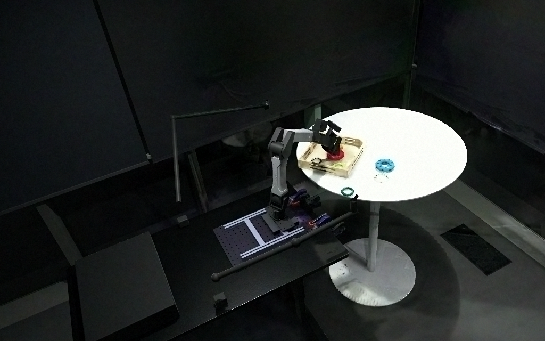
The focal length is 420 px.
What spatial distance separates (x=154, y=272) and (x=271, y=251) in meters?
0.58

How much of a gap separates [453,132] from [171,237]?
5.440 feet

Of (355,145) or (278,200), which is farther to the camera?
(355,145)

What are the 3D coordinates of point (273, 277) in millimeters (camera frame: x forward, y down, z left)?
(1848, 471, -6)

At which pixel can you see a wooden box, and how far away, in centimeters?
(311,151), 236.7 centimeters

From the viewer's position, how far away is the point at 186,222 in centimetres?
214.9

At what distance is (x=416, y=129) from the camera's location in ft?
8.05

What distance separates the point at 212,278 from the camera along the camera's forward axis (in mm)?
1660

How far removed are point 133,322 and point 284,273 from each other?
652mm

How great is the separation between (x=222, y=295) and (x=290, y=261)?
346 mm

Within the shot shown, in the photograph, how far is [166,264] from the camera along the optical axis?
1.98 m

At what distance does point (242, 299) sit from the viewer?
1.77 m

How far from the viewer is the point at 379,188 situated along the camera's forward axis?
81.39 inches

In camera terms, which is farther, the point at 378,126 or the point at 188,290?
the point at 378,126

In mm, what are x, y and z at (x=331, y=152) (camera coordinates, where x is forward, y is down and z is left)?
(2183, -93, -307)

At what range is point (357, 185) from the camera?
210.9 cm

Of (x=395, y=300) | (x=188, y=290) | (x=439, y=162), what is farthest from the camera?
(x=395, y=300)

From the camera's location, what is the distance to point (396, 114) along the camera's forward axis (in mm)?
2613
